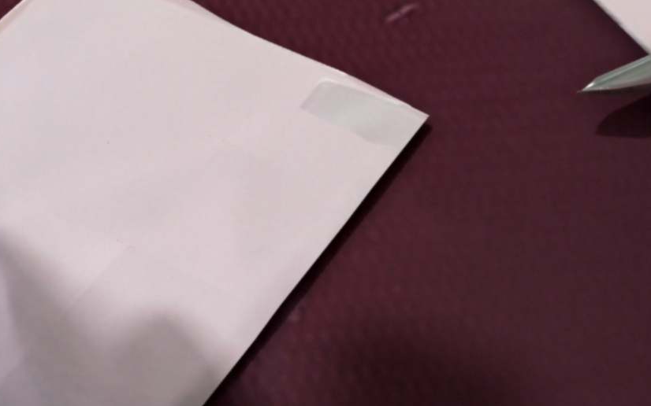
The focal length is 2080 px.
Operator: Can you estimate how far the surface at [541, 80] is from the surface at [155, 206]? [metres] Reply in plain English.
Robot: Straight-line distance, the surface at [155, 206] to the surface at [541, 80]: 0.093 m.
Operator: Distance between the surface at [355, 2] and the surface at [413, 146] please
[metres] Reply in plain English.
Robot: Between the surface at [355, 2] and the surface at [413, 146], the distance is 0.047 m.
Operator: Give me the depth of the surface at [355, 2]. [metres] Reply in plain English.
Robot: Measured from the camera, the surface at [355, 2] is 0.468 m away.
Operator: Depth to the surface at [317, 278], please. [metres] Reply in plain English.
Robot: Seen from the camera, the surface at [317, 278] lies at a depth of 0.410 m.
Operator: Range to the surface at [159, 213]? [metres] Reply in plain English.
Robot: The range from the camera to the surface at [159, 213] is 0.413 m.
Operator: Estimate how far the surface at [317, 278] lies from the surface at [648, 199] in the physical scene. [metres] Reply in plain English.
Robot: The direct distance between the surface at [648, 199] and the surface at [317, 278] works out to 0.072 m.
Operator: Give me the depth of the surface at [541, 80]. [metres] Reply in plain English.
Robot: The estimated depth of the surface at [541, 80] from the camera is 0.452 m.
